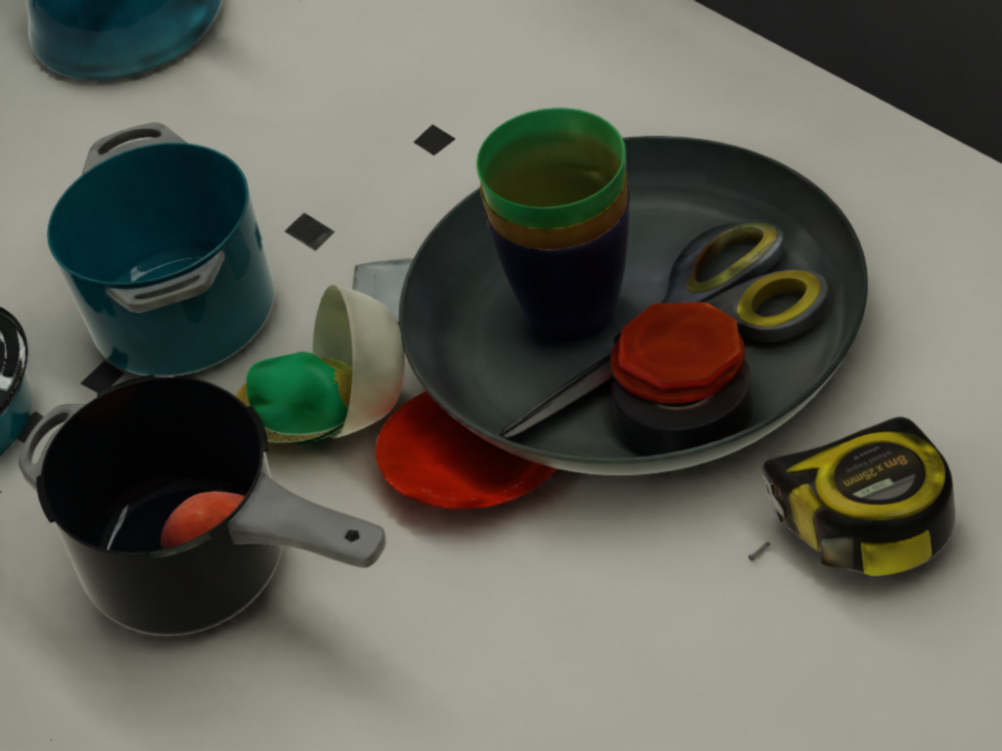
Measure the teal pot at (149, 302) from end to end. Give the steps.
True size: about 15.0 cm
Opposite edges: (109, 134), (219, 362)
Apparent size = sqrt((219 - 109)^2 + (362 - 134)^2) = 253 px
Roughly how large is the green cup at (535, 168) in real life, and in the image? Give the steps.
True size: about 7.8 cm
Opposite edges: (476, 168), (625, 168)
Apparent size = 625 - 476 = 149 px
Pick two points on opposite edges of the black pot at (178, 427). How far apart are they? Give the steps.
True size: about 12.8 cm
Opposite edges: (155, 377), (244, 609)
Apparent size = sqrt((244 - 155)^2 + (609 - 377)^2) = 248 px
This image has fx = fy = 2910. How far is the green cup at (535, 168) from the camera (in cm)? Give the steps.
Distance = focal length * true size / apparent size = 2910 * 7.8 / 149 = 152.3 cm
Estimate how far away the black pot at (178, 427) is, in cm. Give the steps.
Distance = focal length * true size / apparent size = 2910 * 12.8 / 248 = 150.2 cm
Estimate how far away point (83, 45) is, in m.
1.80
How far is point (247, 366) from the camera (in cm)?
161.7
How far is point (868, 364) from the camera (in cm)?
153.1
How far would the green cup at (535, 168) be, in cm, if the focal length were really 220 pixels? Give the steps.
Distance = focal length * true size / apparent size = 220 * 7.8 / 149 = 11.5 cm
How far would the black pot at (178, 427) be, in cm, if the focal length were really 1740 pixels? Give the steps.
Distance = focal length * true size / apparent size = 1740 * 12.8 / 248 = 89.8 cm
